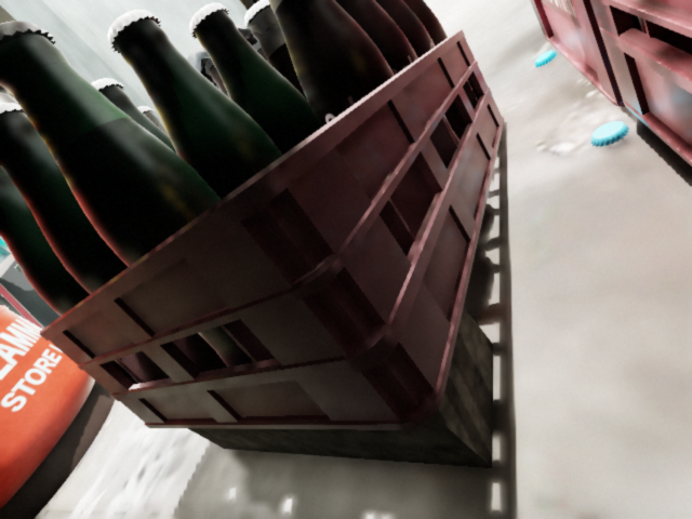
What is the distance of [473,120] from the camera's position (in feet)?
0.97

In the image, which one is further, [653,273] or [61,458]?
[61,458]

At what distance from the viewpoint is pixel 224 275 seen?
0.12 meters

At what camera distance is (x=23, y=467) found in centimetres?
46.8

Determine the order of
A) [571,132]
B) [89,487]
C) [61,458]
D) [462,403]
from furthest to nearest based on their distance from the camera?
[61,458] > [89,487] > [571,132] > [462,403]

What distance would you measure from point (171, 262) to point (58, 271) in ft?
0.50

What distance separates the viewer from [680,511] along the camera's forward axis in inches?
4.96

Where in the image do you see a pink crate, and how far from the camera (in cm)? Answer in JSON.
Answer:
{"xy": [396, 222], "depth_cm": 16.4}

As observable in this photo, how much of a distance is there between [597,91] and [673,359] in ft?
0.90

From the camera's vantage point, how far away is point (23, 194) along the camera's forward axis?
191 millimetres

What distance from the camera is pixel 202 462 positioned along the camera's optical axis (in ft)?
1.07

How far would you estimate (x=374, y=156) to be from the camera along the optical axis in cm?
15.8

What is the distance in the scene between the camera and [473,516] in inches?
6.48

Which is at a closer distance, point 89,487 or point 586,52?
point 586,52

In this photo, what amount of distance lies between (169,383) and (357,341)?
0.460 ft

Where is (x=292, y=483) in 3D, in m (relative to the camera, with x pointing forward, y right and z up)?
(0.244, -0.036, -0.152)

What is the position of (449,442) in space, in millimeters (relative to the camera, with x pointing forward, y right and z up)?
(165, 47, -84)
